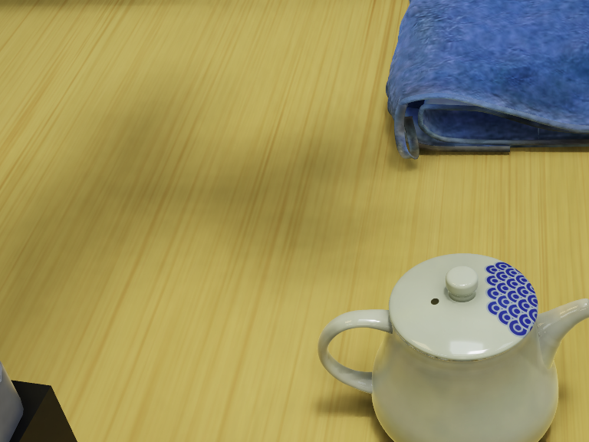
camera depth of the white teapot lid near (475, 311) (centimeters) = 40.3
distance from camera to the point at (327, 359) (centimeters) = 43.8
the point at (471, 65) depth value (centimeters) = 61.2
the point at (406, 424) depth from viewpoint (centimeters) = 42.2
3D dist the point at (327, 359) to the white teapot lid near (475, 311) (centimeters) = 7.5
the point at (411, 303) distance to camera (centimeters) = 41.4
viewer distance to the point at (510, 308) (centimeters) = 40.4
